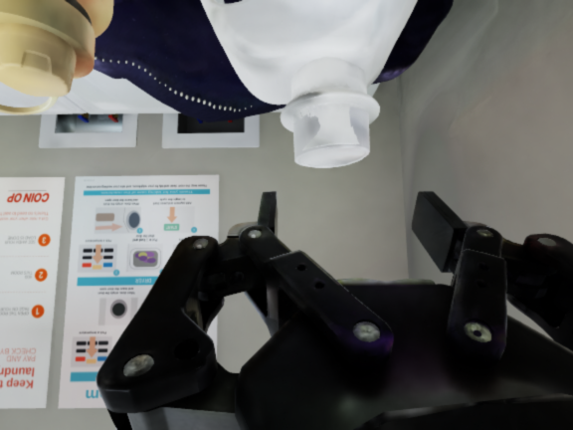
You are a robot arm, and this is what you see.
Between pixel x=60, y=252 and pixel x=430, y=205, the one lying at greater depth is pixel x=60, y=252.
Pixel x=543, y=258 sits 11.0 cm from the camera.
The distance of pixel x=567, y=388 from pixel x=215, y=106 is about 46.2 cm.
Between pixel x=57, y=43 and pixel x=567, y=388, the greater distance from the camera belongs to pixel x=57, y=43.
